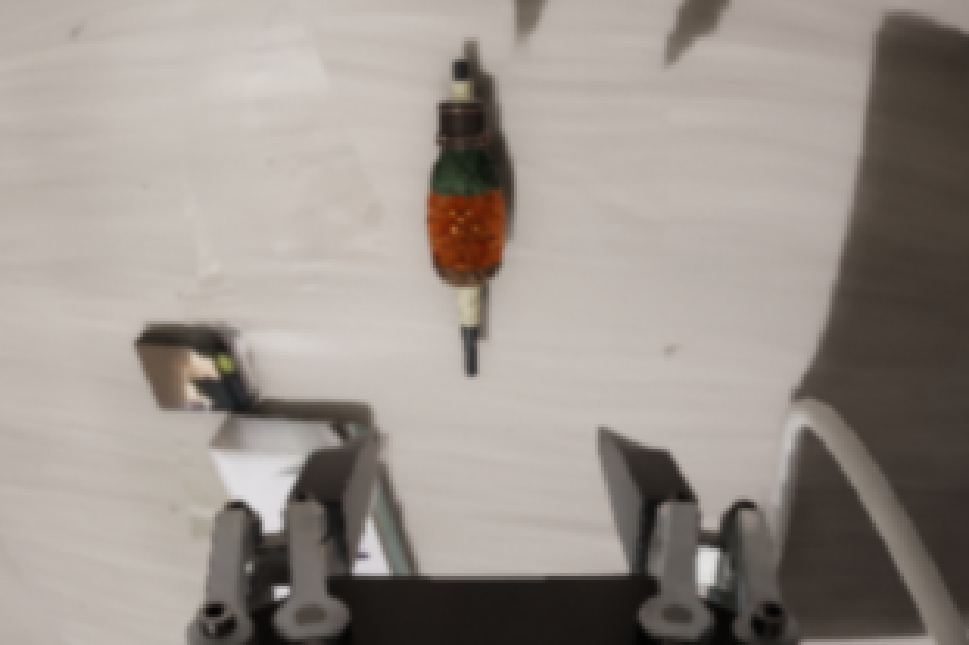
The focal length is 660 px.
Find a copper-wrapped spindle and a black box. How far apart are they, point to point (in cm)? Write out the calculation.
Copper-wrapped spindle: pixel (475, 222), depth ≈ 30.2 cm
Black box: pixel (200, 378), depth ≈ 39.3 cm
Difference in the image plane ≈ 19.0 cm
Depth difference = 39.3 − 30.2 = 9.1 cm
Distance = √(difference in the image plane² + depth difference²) = √(19.0² + 9.1²) = 21.1 cm
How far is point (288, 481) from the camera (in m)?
0.403
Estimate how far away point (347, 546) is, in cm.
13.9
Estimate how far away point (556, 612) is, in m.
0.098
